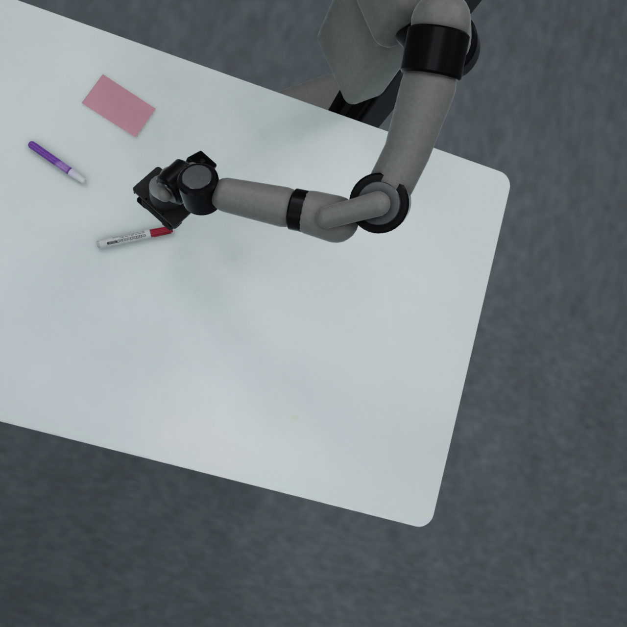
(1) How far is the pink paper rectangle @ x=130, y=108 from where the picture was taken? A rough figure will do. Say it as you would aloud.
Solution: One hundred forty centimetres
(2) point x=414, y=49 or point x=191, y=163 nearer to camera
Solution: Point x=414, y=49
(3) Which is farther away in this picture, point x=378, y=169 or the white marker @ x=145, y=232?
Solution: The white marker @ x=145, y=232
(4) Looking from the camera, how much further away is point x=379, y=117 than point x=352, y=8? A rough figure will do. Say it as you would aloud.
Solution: Fifty-three centimetres
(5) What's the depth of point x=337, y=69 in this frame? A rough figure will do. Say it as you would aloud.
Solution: One hundred thirty-eight centimetres
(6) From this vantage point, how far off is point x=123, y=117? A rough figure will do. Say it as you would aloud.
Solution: One hundred forty centimetres
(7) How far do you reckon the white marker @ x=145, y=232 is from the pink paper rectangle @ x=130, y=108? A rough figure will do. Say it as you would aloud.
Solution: Twenty-six centimetres
